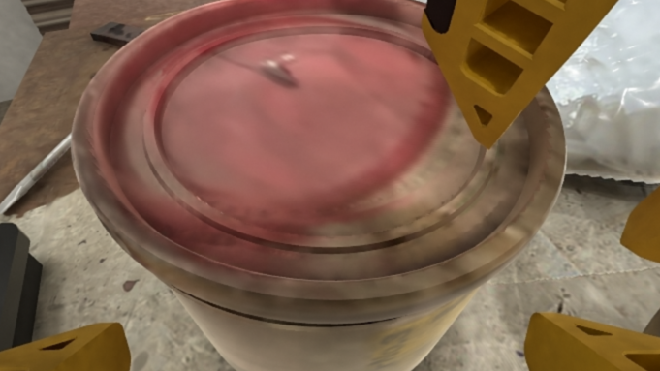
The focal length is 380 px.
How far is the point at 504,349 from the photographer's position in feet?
0.590

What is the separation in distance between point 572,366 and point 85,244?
23.7 centimetres

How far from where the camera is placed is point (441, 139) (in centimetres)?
12.3

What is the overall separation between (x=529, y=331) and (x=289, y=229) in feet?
0.210

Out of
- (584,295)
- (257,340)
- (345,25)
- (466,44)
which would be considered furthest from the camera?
(584,295)

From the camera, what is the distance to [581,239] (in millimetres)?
221

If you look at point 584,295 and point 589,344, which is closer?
point 589,344

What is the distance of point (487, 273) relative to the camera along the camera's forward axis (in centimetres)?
8.4

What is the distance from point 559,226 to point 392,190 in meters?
0.171

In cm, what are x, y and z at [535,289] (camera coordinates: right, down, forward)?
(10.8, 5.4, 20.0)

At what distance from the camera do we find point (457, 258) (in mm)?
83

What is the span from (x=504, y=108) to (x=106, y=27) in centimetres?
43.8

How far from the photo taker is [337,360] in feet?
0.379

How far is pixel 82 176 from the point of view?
93 millimetres

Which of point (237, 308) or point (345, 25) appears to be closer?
point (237, 308)

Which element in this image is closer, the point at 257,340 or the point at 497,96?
the point at 497,96

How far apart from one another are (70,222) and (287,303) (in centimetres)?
21.4

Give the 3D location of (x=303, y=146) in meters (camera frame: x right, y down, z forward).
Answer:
(-0.008, -0.012, 0.118)

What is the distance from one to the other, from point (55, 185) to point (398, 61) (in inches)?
9.34

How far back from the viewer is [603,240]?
0.221m

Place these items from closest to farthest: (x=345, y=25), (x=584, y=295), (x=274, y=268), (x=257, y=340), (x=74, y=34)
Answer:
(x=274, y=268)
(x=257, y=340)
(x=345, y=25)
(x=584, y=295)
(x=74, y=34)

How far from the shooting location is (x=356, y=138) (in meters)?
0.121

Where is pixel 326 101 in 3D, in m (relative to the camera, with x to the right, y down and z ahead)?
(-0.001, -0.030, 0.133)
